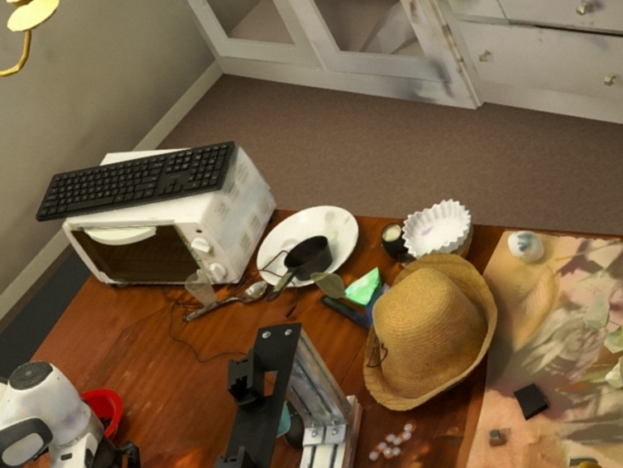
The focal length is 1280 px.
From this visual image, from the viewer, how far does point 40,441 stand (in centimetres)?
204.6

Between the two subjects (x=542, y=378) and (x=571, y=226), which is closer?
(x=542, y=378)

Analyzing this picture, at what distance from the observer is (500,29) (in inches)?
141.74

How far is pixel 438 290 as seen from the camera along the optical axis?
7.192 ft

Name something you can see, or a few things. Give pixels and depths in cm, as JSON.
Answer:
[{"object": "black keyboard", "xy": [174, 185], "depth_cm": 256.6}, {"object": "white fluted cup", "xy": [444, 229], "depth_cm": 243.0}, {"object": "straw hat", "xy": [421, 322], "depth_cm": 215.3}, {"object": "white toaster oven", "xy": [205, 235], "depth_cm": 250.1}]

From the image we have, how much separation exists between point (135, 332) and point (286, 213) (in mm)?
405

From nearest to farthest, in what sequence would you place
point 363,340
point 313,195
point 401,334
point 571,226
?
point 401,334, point 363,340, point 571,226, point 313,195

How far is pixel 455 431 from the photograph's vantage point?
2.134 m

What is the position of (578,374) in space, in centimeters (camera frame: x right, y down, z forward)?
(43.9, 23.1, 211.2)

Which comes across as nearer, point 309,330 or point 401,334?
point 401,334

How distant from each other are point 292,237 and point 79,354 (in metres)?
0.508

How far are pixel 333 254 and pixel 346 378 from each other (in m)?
0.325

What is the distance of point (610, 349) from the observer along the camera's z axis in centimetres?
204.4

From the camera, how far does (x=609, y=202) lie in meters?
3.456

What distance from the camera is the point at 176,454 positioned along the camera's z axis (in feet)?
7.719

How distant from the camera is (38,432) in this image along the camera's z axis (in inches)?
80.11

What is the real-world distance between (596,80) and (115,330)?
5.241ft

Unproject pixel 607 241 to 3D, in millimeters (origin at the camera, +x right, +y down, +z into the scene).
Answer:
(529, 13, 2292)
